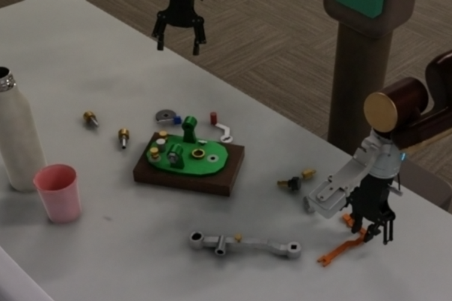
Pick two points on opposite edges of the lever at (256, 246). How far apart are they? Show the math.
Physical size ≈ 18.2 cm
Edges: (189, 241), (301, 250)
Apparent size = √((301 - 189)² + (250 - 241)²) = 112 px
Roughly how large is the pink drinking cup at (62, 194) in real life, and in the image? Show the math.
Physical size ≈ 10.1 cm
Edges: (49, 165), (74, 220)
Apparent size = √((74 - 49)² + (220 - 165)²) = 60 px
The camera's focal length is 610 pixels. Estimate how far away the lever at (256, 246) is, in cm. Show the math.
Distance = focal length · physical size / apparent size = 610 · 18.2 / 112 = 99.1 cm
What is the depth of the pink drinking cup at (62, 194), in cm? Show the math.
Distance = focal length · physical size / apparent size = 610 · 10.1 / 60 = 102.7 cm
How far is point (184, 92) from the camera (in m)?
1.335
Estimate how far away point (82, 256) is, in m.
0.982
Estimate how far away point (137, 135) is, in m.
1.216
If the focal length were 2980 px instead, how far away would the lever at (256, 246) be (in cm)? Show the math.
Distance = focal length · physical size / apparent size = 2980 · 18.2 / 112 = 484.2 cm
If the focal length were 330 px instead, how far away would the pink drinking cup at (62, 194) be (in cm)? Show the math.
Distance = focal length · physical size / apparent size = 330 · 10.1 / 60 = 55.5 cm
